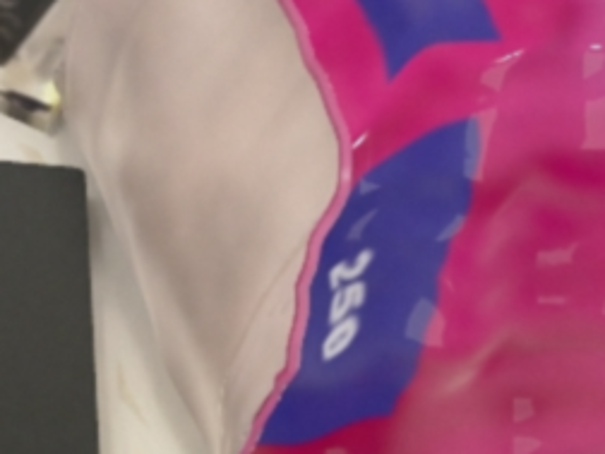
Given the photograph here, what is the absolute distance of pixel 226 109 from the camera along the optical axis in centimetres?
80.7

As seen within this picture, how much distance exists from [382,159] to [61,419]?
0.074 metres

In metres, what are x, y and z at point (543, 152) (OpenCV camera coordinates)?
(0.038, -0.012, 0.781)

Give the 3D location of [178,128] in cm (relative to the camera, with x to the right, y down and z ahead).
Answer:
(-2.0, -1.6, 81.6)

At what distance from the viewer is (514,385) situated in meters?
0.813

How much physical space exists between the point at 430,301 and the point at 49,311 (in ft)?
0.246

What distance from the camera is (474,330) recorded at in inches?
31.21

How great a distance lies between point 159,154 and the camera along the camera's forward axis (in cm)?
82.0

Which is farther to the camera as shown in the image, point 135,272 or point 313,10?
point 135,272

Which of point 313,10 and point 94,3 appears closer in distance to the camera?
point 313,10

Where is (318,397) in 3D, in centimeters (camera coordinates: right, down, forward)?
(0.2, 2.7, 79.5)

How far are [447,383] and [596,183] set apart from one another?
1.60 inches

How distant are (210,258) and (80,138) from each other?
0.074 meters

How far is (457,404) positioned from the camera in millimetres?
805

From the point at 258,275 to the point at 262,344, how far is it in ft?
0.036

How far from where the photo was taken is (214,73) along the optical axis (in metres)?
0.812

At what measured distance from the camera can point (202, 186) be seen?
0.803 meters

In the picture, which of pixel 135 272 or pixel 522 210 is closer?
pixel 522 210

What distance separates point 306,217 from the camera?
781mm

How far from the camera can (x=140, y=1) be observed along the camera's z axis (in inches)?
32.86

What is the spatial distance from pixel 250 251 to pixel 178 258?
2.3 centimetres
